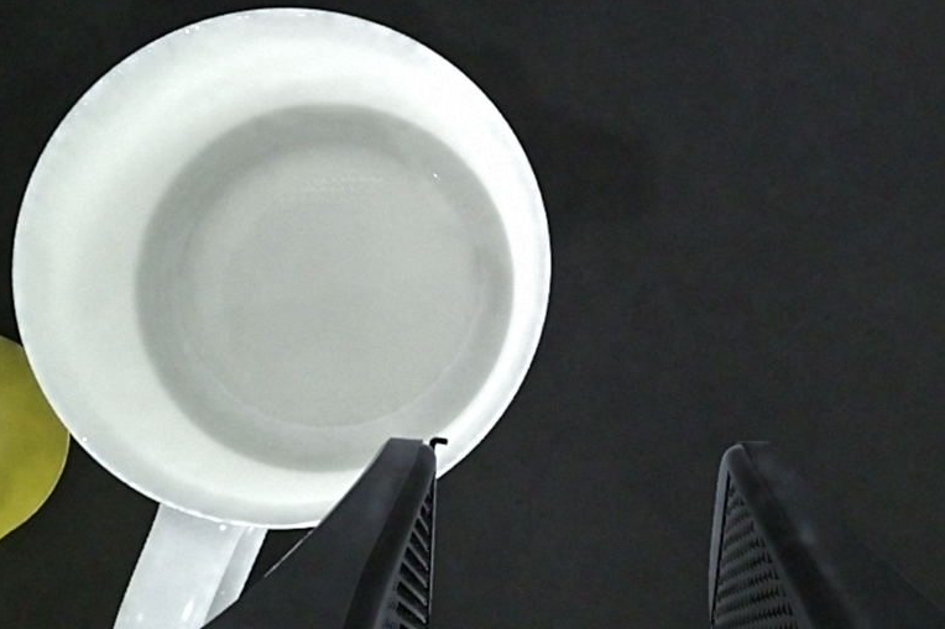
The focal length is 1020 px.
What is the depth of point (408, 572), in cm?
10.0
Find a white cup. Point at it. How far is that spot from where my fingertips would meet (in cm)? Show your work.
Where the fingertips would meet: at (577, 505), depth: about 12.3 cm
White cup: at (244, 295), depth: about 24.0 cm
Forward = object depth - fingertip depth = 24.0 - 12.3 = 11.7 cm
Right of the fingertips: about -7.7 cm
Down from the fingertips: about -1.8 cm
Total distance = sqrt(forward^2 + right^2 + down^2) = sqrt(11.7^2 + (-7.7)^2 + (-1.8)^2) = 14.1 cm
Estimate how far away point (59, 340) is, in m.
0.162
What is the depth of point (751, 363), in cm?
26.2
